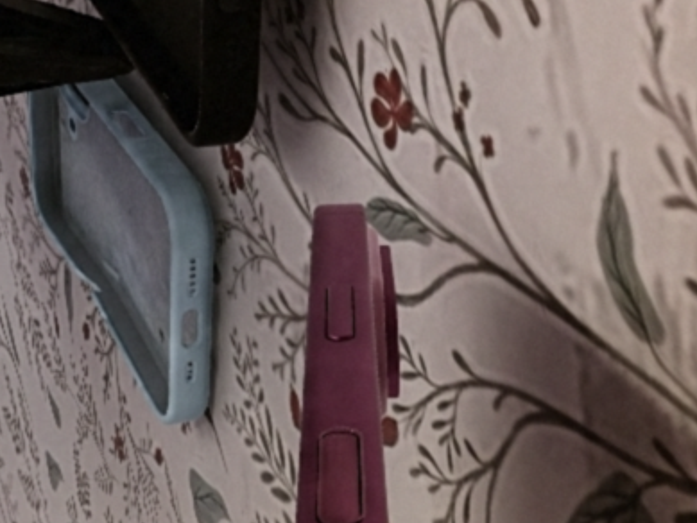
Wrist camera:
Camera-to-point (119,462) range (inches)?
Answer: 19.0
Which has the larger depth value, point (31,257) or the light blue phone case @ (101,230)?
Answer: point (31,257)
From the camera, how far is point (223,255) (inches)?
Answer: 13.6
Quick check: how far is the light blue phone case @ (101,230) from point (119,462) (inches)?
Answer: 3.7
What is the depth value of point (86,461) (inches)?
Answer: 20.9
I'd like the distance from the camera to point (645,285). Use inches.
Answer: 7.4
